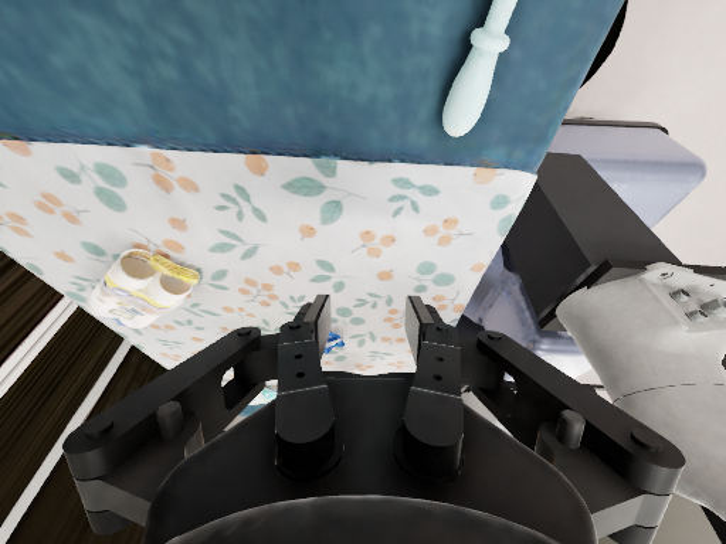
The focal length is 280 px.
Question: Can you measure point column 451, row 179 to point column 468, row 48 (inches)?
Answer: Just about 4.3in.

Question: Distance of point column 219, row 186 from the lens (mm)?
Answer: Depth: 306mm.

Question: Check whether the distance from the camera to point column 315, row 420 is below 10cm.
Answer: yes

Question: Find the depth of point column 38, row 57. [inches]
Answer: Maybe 8.7in.

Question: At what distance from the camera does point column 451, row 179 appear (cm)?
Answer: Somewhere near 28.8cm.

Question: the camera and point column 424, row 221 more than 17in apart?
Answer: no

